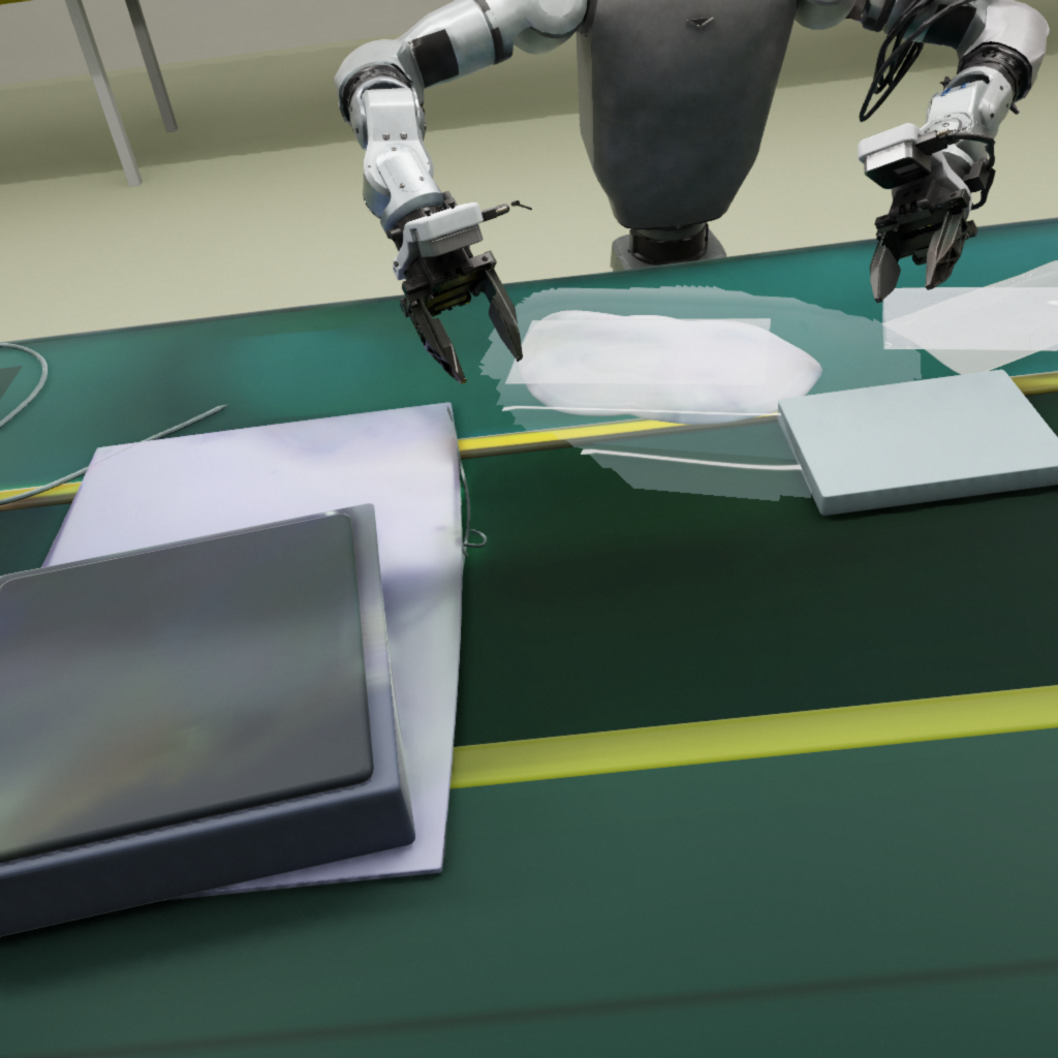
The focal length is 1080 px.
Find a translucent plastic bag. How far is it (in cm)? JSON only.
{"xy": [959, 310], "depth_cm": 106.0}
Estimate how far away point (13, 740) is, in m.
0.66
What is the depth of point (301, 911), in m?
0.62
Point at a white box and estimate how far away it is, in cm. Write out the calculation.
Position in the image: (858, 458)
Edge pixels: (797, 458), (1047, 424)
Apparent size = √((1047 - 797)² + (458 - 424)²) = 252 px
Real size ≈ 20.5 cm
Depth = focal length · real size / apparent size = 1080 · 20.5 / 252 = 87.9 cm
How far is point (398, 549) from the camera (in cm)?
86.5
